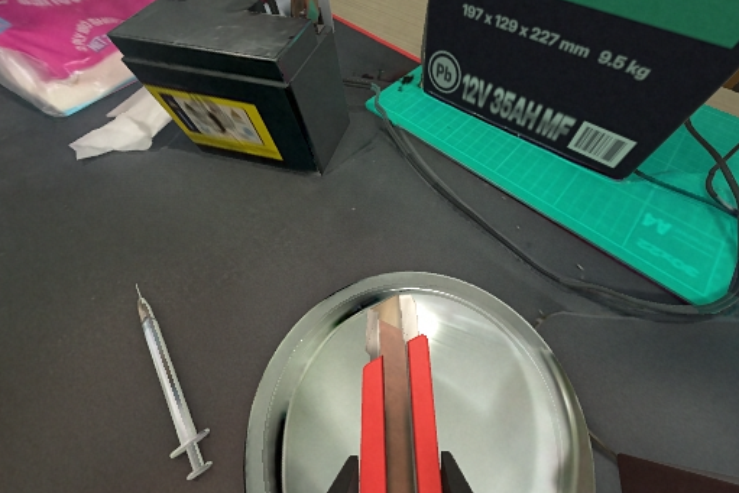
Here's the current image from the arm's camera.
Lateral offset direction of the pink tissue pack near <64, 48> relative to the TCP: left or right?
The pink tissue pack near <64, 48>? left.

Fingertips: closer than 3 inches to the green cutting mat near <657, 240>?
No

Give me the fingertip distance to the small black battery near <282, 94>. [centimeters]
approx 18.8 centimeters

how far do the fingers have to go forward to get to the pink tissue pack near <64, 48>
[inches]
Around 7.9 inches forward.

